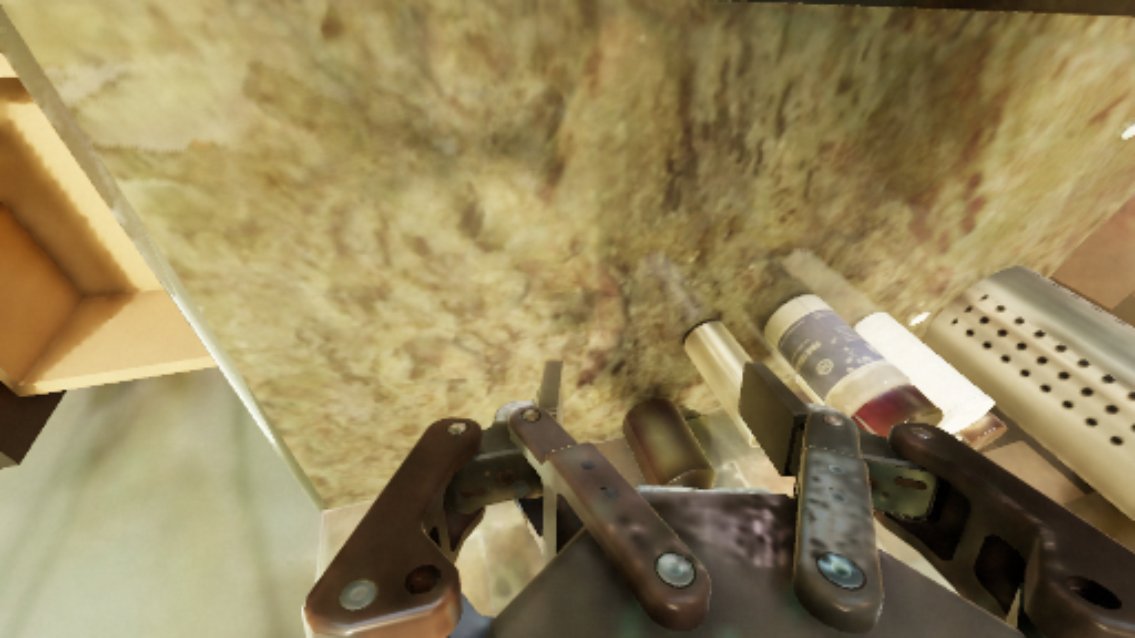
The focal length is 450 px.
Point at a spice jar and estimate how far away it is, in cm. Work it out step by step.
Position in the image: (801, 342)
Endpoints: (776, 310), (873, 396)
Apparent size = √((873 - 776)² + (396 - 310)²) = 130 px
True size ≈ 8.0 cm
Depth = focal length · true size / apparent size = 450 · 8.0 / 130 = 27.7 cm
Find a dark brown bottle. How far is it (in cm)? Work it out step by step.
Position in the image: (655, 437)
Endpoints: (638, 467), (693, 435)
Apparent size = √((693 - 638)² + (467 - 435)²) = 64 px
True size ≈ 4.6 cm
Depth = focal length · true size / apparent size = 450 · 4.6 / 64 = 32.3 cm
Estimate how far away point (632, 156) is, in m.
0.202
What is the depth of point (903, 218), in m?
0.288
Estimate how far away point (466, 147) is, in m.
0.178
